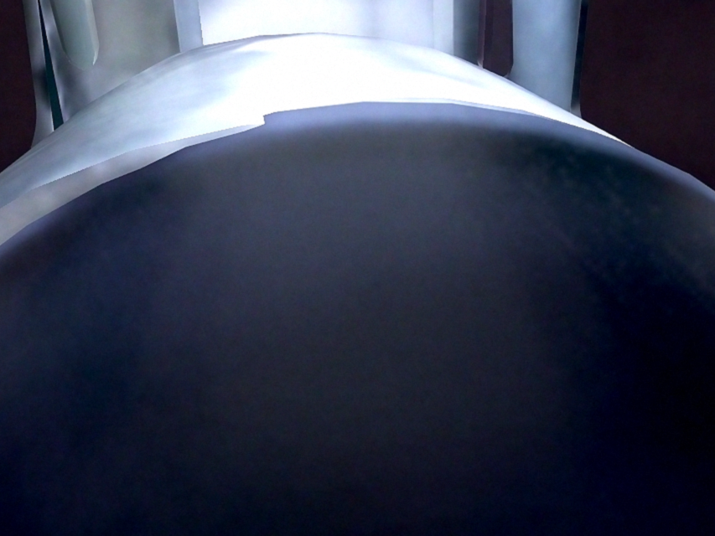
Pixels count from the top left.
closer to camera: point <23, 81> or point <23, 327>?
point <23, 327>
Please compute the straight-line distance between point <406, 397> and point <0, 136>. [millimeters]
88 millimetres
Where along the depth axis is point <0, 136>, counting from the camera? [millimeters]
122 millimetres
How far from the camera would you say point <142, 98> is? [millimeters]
91 millimetres
